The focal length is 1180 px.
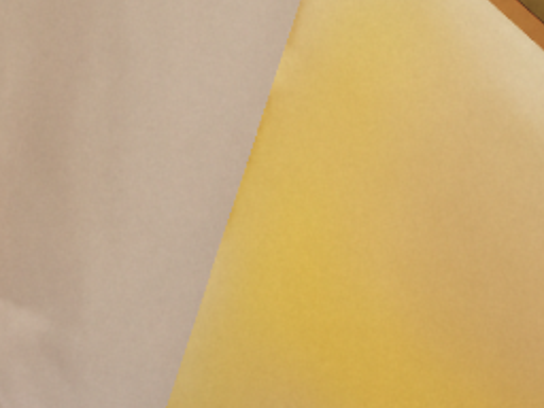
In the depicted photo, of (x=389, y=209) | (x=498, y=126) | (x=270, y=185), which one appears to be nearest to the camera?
(x=498, y=126)

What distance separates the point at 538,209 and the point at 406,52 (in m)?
0.04

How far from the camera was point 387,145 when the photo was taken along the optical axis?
8.48 inches

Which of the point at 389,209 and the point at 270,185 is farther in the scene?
the point at 270,185

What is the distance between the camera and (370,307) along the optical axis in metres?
0.24

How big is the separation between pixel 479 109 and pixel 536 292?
3.4 cm

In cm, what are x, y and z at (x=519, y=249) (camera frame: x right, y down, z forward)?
(4.3, 0.8, 20.2)

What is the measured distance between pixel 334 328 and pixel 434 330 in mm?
29

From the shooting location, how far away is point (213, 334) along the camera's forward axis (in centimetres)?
28.5

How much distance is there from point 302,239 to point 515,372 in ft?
0.18

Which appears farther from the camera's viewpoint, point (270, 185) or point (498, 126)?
point (270, 185)

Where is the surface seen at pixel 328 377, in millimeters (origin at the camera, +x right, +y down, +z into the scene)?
(12, 38, 258)

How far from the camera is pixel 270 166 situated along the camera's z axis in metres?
0.24

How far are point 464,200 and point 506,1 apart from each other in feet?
0.12

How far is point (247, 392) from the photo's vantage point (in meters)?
0.28

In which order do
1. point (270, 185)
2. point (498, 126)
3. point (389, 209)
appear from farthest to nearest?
point (270, 185), point (389, 209), point (498, 126)

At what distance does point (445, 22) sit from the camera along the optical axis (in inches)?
7.64

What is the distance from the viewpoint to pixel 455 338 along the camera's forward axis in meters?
0.22

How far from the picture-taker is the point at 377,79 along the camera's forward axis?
21.1cm

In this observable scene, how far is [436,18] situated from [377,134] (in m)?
0.03

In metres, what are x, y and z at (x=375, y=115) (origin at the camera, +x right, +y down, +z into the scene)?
(0.019, -0.016, 0.215)

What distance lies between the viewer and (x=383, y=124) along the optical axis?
21.4 centimetres
